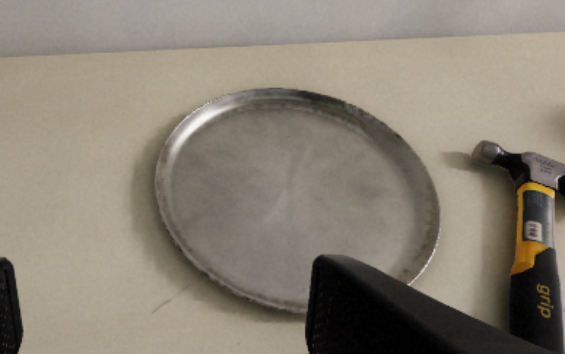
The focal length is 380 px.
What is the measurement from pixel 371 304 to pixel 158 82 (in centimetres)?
44.4

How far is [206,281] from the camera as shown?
305mm

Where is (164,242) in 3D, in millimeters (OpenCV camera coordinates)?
(-109, 58, 317)

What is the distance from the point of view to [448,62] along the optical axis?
0.57 m

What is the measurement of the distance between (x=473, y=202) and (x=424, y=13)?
0.28 metres

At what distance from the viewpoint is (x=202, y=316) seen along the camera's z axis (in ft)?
0.94

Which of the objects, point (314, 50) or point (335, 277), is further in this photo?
point (314, 50)

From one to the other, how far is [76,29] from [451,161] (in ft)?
1.49

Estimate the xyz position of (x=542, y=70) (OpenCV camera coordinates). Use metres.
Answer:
(0.300, -0.129, 0.586)

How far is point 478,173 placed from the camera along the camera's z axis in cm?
44.7

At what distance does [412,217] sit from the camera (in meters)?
0.39

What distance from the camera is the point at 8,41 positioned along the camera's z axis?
1.359ft

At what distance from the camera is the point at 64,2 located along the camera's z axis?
404 mm

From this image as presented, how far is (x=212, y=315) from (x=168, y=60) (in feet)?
1.10

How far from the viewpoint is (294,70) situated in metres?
0.51
